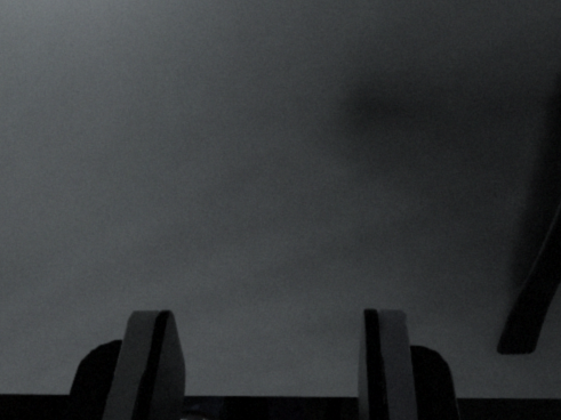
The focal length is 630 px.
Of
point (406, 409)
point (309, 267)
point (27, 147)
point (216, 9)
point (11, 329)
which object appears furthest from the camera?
point (11, 329)

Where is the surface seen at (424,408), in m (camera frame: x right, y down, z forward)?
(0.021, 0.030, 0.094)

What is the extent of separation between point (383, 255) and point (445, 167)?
1.48 inches

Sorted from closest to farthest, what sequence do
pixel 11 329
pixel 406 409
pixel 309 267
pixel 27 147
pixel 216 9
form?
pixel 406 409 → pixel 216 9 → pixel 27 147 → pixel 309 267 → pixel 11 329

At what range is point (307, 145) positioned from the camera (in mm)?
166

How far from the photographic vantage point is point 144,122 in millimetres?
162

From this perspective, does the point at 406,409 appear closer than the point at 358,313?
Yes

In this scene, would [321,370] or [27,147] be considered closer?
[27,147]

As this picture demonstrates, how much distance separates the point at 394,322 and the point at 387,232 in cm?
8.9

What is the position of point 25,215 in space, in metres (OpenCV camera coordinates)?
(-0.073, 0.001, 0.185)

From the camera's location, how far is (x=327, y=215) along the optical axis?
0.18 m

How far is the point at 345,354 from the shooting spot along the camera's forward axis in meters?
0.23

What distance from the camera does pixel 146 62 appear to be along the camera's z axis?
15.0cm

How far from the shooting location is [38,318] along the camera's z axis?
0.22 metres

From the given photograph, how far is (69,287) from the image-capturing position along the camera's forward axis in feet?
0.68

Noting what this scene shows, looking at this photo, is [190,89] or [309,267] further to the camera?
[309,267]

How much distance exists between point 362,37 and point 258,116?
0.110 ft

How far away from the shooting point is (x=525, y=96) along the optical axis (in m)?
0.15

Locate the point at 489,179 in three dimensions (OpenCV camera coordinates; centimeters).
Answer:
(5.8, -0.8, 17.3)

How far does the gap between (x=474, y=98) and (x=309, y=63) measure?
0.04 meters

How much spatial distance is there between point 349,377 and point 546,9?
15.3 cm

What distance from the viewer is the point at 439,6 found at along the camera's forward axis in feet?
0.46
